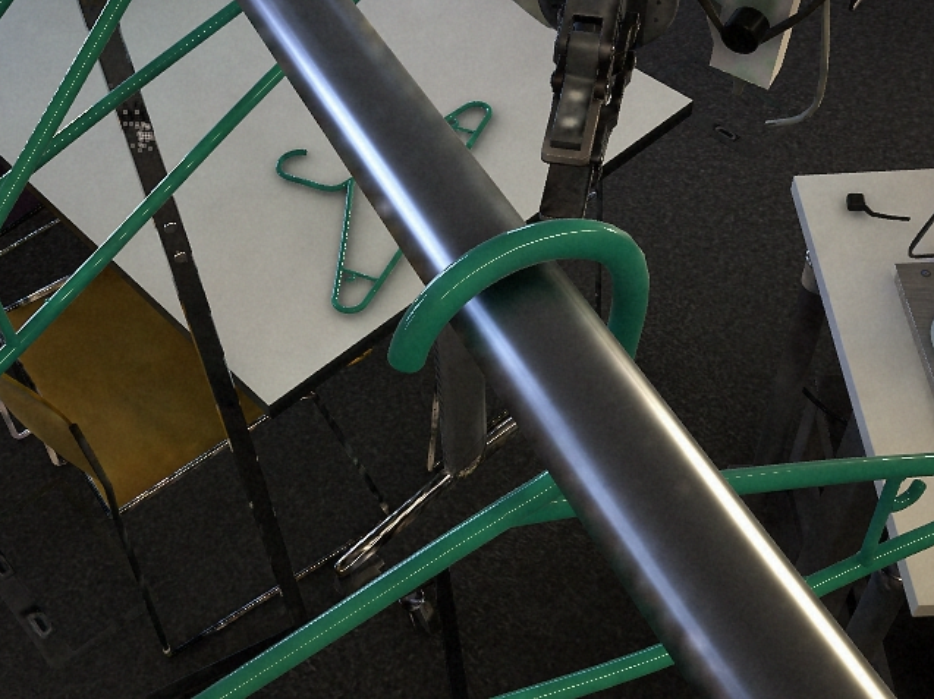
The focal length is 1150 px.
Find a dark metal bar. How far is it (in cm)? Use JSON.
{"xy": [755, 644], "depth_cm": 17.6}
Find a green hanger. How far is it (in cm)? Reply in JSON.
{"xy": [318, 186], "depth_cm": 151.3}
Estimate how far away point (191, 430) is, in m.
1.684
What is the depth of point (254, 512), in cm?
146.4
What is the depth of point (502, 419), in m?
2.174
